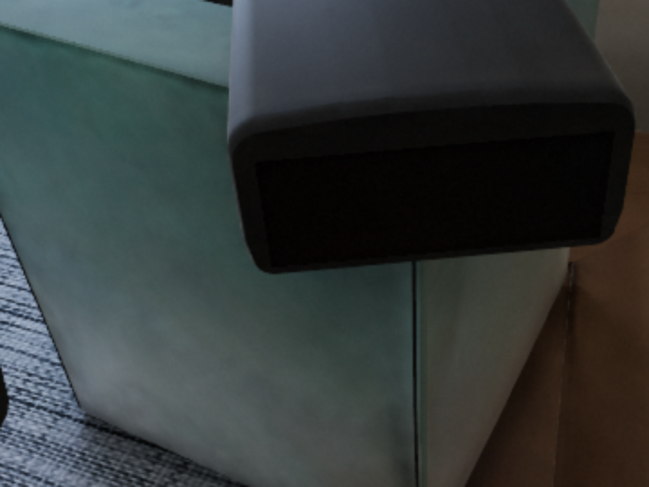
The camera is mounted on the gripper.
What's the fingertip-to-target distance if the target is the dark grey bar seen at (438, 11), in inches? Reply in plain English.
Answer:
Right now, the dark grey bar seen at (438, 11) is 2.0in from the gripper tips.
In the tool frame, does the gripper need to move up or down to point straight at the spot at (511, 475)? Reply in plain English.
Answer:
In gripper coordinates, pointing straight at the spot at (511, 475) requires the gripper to move down.
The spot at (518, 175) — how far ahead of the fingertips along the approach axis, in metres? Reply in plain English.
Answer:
The approach-axis offset between the TCP and the spot at (518, 175) is 0.027m.
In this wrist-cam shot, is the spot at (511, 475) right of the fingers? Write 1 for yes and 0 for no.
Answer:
1
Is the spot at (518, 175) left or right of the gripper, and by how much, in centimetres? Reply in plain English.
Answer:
The TCP must translate sideways to align with the spot at (518, 175), by 1.6cm to the right.
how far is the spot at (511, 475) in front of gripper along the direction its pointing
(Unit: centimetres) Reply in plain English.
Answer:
The fingertips would draw even with the spot at (511, 475) after a forward move of 11.0cm.
